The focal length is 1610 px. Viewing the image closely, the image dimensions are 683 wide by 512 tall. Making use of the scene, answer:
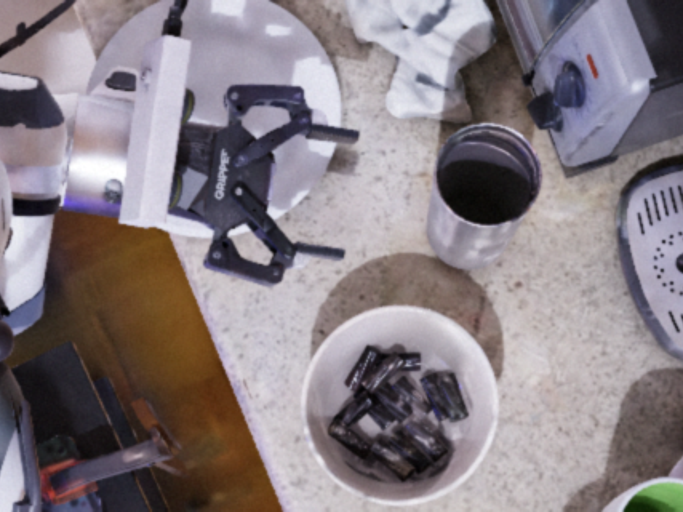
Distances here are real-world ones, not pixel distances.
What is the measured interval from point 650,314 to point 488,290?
13.6cm

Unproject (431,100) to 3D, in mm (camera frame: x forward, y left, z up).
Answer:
(1384, -77, 134)

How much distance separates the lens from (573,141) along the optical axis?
128.6cm

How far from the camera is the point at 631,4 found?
3.900 feet

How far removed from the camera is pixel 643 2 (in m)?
1.189

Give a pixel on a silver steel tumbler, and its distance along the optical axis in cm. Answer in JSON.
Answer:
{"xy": [483, 205], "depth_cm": 136.4}

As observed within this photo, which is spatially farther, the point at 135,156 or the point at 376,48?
the point at 376,48

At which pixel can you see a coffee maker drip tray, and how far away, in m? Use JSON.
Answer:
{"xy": [680, 304], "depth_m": 1.337}

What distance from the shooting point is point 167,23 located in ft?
3.737

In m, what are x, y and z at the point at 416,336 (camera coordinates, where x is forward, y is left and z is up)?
(1.319, -0.062, -0.066)

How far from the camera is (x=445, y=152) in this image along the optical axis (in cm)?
120.8

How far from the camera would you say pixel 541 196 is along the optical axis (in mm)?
1377

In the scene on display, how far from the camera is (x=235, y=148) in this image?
1209 millimetres

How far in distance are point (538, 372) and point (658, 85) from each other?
0.287 m

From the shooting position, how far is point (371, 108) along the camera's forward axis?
1393mm

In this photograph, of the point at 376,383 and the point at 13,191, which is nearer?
the point at 13,191

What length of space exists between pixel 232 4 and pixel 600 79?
353 mm

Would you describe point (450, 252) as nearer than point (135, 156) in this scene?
No

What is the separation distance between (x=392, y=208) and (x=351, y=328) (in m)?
0.139
